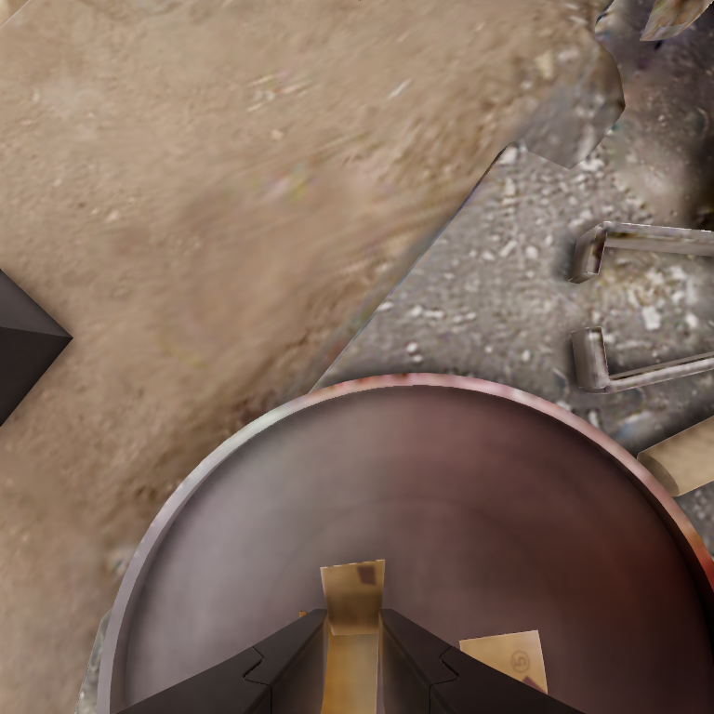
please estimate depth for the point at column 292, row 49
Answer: 22.7 centimetres or so.
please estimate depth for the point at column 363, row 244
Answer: 17.2 centimetres or so.
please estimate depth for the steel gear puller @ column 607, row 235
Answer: 13.4 centimetres or so.
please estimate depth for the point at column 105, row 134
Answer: 23.9 centimetres or so.
